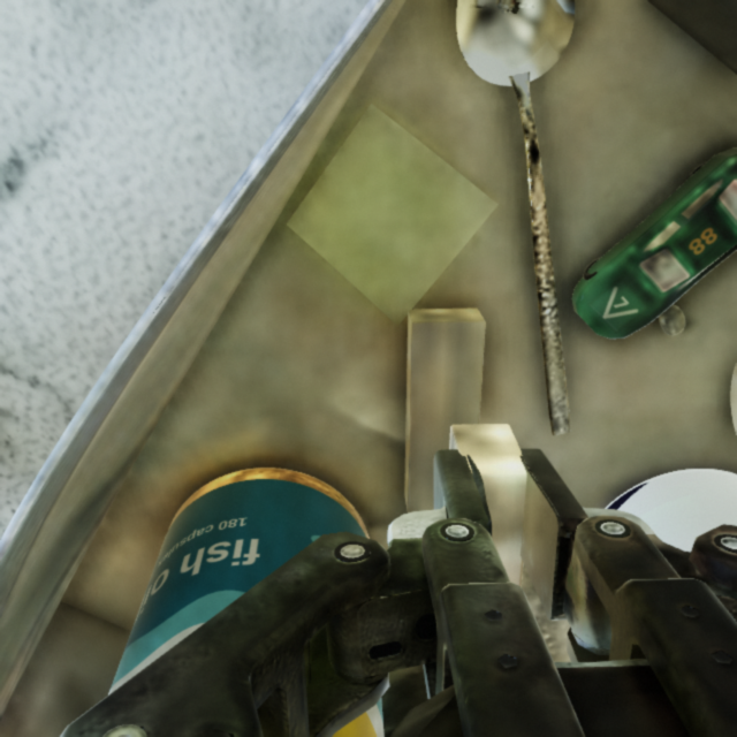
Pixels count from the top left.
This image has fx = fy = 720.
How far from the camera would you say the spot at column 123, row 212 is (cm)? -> 23.6 centimetres
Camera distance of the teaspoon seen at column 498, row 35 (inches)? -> 8.5 inches
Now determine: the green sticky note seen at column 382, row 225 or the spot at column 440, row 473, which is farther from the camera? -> the green sticky note seen at column 382, row 225
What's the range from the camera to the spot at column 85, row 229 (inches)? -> 9.4 inches
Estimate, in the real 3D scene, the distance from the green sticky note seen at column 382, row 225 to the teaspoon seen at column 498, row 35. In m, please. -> 0.066 metres
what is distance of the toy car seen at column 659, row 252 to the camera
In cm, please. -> 23.0 centimetres
